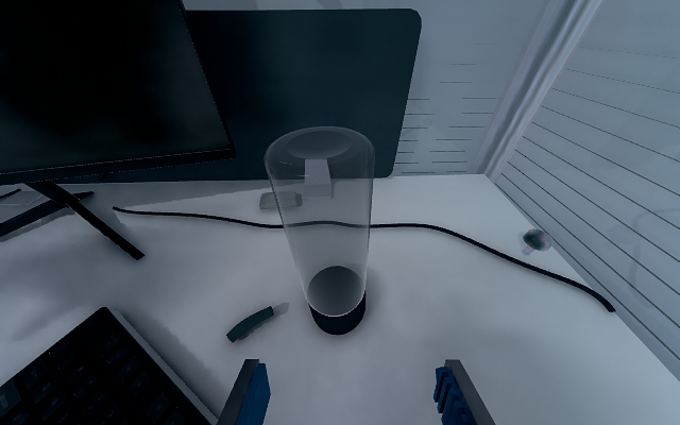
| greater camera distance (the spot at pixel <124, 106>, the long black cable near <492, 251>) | The long black cable near <492, 251>. |
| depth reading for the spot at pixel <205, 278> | 0.272 m. |
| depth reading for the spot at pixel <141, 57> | 0.212 m. |
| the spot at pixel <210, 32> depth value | 0.266 m. |
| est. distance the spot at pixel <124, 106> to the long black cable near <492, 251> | 0.485 m. |
